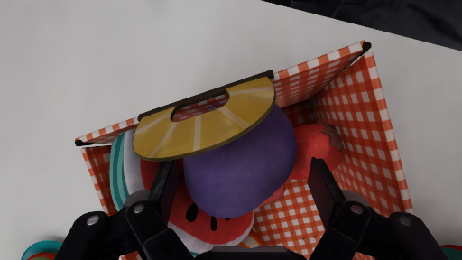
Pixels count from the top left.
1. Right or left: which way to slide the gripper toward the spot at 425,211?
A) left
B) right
B)
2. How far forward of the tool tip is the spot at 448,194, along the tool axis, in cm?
1.9 centimeters
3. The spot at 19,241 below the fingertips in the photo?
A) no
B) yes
B)
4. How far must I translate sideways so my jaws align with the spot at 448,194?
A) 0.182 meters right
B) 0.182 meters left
A)
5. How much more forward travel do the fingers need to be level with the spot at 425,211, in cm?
1.6 centimeters
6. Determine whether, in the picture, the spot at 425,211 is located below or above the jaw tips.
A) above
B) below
B)
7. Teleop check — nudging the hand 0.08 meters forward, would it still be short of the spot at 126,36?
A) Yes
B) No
A)
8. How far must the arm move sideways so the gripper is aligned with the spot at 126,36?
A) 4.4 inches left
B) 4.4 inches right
A)
